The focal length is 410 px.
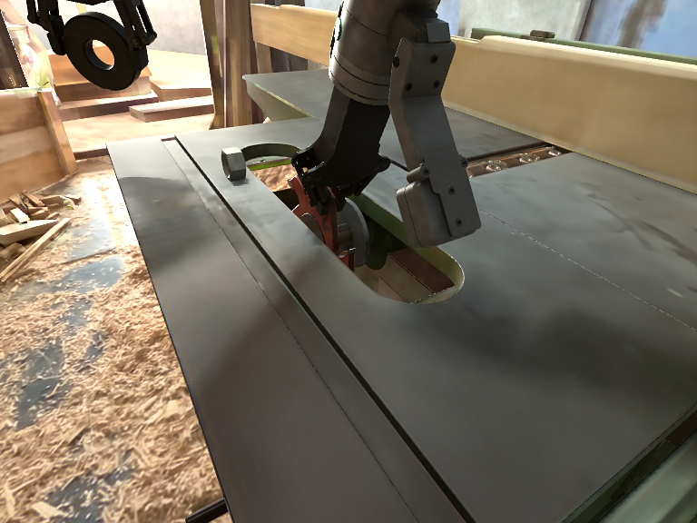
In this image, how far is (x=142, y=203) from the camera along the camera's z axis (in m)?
0.422

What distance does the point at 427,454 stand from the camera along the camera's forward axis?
0.208 m

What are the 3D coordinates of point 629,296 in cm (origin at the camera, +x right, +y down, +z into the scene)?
(22.3, 2.8, 32.2)

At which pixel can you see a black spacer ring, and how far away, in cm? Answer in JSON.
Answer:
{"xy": [96, 74], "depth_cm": 40.4}

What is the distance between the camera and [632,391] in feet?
0.805

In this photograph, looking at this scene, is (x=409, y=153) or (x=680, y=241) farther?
(x=680, y=241)

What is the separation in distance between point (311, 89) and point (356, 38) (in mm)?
676

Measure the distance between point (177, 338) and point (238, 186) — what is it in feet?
0.784

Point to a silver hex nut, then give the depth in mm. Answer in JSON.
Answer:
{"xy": [237, 172], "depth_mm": 463}

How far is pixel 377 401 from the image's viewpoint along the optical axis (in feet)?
0.786

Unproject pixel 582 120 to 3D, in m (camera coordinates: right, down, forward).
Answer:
(0.334, -0.201, 0.580)

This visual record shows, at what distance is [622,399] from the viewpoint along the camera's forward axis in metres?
0.241

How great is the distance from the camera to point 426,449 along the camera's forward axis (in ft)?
0.690

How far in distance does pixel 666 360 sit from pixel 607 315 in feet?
0.150

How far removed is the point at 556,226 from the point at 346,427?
1.028ft

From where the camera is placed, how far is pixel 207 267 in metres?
0.335

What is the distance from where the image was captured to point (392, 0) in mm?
230

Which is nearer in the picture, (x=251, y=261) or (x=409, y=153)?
(x=409, y=153)

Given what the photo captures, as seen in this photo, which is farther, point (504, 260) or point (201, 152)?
point (201, 152)
